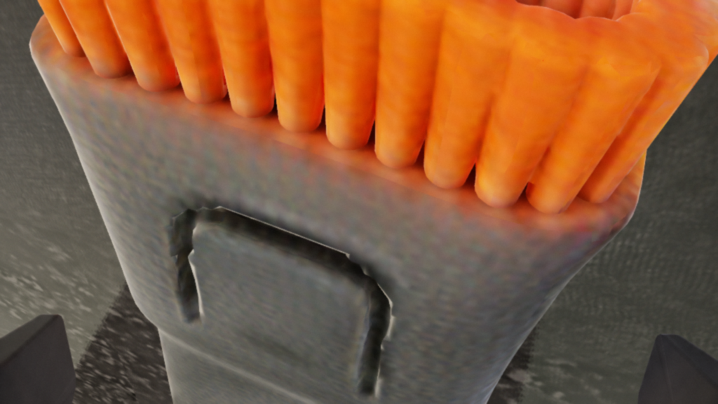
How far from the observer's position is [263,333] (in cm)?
7.7

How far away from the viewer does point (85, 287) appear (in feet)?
1.160

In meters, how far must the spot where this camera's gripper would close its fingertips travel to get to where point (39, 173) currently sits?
0.201

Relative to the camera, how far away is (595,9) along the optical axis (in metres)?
0.062

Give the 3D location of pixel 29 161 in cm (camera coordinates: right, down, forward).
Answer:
(-11.4, -1.4, 27.5)

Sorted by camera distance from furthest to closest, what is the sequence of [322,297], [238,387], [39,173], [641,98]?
[39,173] → [238,387] → [322,297] → [641,98]

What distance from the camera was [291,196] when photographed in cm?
6.2

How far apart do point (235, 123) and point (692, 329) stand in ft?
0.628

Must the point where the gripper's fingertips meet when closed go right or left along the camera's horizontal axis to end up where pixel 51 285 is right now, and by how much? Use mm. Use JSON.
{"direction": "left", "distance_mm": 142}

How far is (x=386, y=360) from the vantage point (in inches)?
2.83

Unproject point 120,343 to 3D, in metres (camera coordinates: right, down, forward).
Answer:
(-0.120, 0.071, 0.400)

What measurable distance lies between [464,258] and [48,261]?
1.044 feet

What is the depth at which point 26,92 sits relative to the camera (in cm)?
23.9

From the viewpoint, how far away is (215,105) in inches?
2.42

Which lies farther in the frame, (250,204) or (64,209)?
(64,209)

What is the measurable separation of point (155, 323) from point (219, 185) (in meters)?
0.031

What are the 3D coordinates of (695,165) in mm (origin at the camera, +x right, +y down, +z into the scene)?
(72, -8, 169)

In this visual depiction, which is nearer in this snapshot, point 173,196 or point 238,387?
point 173,196

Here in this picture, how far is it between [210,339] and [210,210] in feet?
0.067

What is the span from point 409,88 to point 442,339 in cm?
2.4

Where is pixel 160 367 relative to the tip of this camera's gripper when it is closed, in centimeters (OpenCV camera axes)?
(-10.2, 6.3, 29.2)

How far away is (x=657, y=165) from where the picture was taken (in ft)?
0.568

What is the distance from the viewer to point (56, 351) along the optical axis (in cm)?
11.1

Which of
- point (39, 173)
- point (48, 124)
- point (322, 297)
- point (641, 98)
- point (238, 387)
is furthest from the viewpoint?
point (39, 173)

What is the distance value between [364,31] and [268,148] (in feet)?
0.048

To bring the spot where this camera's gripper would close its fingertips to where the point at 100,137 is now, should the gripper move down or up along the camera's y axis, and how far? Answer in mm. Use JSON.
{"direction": "up", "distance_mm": 28}

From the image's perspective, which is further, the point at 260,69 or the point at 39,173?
the point at 39,173
